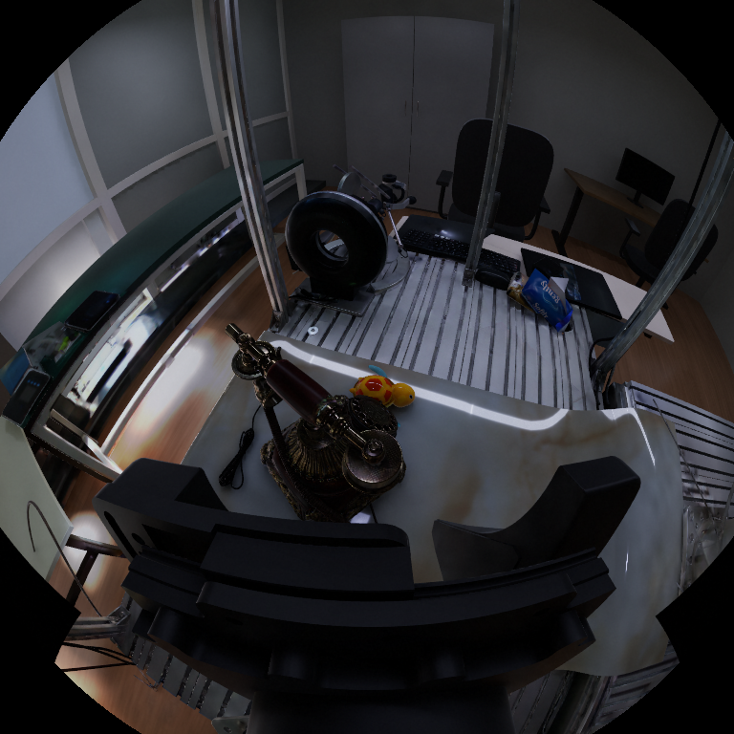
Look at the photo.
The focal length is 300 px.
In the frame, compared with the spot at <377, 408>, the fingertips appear lower.
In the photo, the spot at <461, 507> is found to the right of the gripper.
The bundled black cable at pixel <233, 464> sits 39.7 centimeters from the gripper's fingertips.
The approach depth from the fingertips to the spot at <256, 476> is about 26.4 centimeters.
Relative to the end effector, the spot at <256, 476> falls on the left.
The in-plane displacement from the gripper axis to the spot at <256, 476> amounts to 19.5 centimeters to the left and 19.5 centimeters down.
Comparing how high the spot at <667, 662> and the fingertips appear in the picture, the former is lower.
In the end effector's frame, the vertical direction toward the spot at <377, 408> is down.
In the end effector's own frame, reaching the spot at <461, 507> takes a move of 14.5 centimeters to the right, 22.0 centimeters down and 22.2 centimeters forward.
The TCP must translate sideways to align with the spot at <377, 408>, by 0.9 centimeters to the right.
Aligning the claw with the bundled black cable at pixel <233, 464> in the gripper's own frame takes 23.6 centimeters to the left and 17.6 centimeters down.
